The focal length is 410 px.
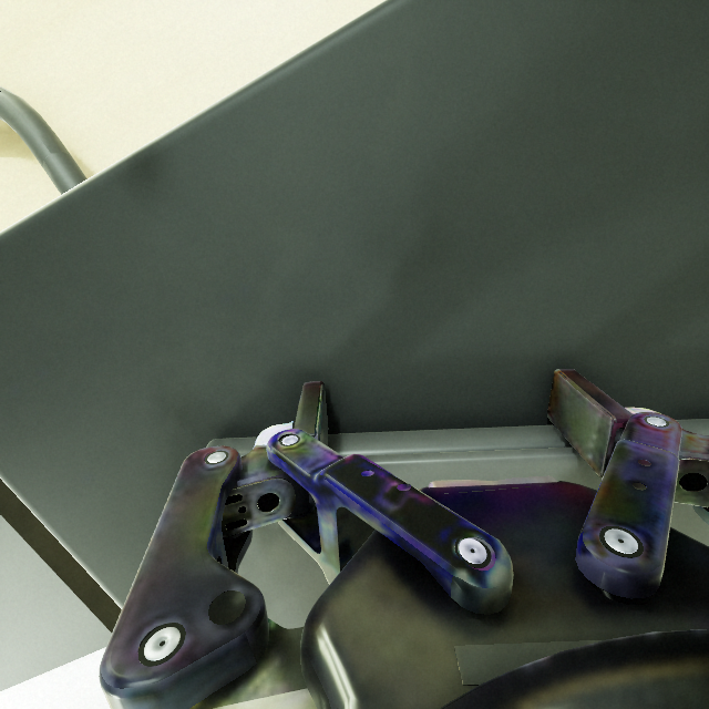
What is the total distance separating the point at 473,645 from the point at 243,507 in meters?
0.064

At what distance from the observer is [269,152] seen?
130 millimetres

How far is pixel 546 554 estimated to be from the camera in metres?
0.076

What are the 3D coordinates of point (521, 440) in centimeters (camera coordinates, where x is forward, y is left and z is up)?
(15.0, -6.1, -3.1)

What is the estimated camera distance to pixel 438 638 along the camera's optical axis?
63mm

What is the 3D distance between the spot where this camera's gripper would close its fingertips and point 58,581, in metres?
0.262

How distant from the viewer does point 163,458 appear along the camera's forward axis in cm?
16.5

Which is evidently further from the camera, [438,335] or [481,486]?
[438,335]

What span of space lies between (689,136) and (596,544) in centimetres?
13.5

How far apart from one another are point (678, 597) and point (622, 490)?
0.019m

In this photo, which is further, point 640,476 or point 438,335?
point 438,335

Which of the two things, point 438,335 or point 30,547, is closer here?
point 438,335

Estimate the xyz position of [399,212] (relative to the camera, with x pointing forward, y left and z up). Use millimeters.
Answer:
(137, -15, 47)

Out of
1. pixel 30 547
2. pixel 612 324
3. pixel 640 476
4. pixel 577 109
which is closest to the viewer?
pixel 640 476

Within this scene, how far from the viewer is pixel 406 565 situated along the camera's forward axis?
2.95 inches

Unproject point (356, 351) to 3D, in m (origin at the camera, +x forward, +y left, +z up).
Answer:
(0.152, -0.001, 0.001)

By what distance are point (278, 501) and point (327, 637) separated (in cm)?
4.8

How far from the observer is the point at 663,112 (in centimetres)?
12.9

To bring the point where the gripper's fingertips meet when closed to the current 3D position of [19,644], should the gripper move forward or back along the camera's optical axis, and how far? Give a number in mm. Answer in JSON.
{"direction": "forward", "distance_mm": 99}

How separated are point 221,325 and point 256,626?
4.11 inches

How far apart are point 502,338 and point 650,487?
7.7 cm

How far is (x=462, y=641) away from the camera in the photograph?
0.062 meters

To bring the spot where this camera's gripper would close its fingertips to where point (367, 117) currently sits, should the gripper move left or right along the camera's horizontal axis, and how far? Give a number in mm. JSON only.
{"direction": "left", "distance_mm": 28}

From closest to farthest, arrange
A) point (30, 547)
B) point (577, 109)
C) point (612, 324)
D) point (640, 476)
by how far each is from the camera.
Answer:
1. point (640, 476)
2. point (577, 109)
3. point (612, 324)
4. point (30, 547)

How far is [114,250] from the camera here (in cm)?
13.9

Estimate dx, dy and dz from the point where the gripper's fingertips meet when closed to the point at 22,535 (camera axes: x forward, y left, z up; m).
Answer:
(0.074, 0.228, -0.095)

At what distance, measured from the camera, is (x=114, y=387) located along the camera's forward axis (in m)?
0.155
